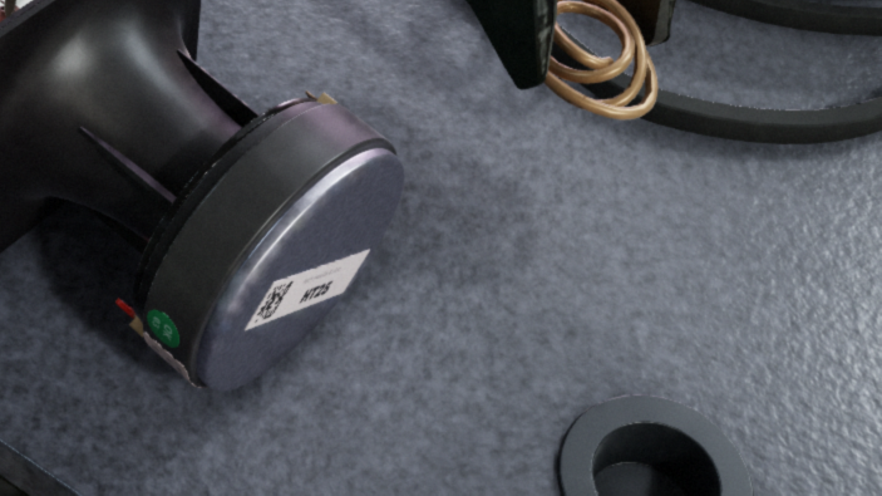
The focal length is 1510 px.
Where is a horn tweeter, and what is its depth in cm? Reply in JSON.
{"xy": [256, 274], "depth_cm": 35.7}
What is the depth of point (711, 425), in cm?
40.7
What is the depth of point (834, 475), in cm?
40.1
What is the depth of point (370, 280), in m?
0.438
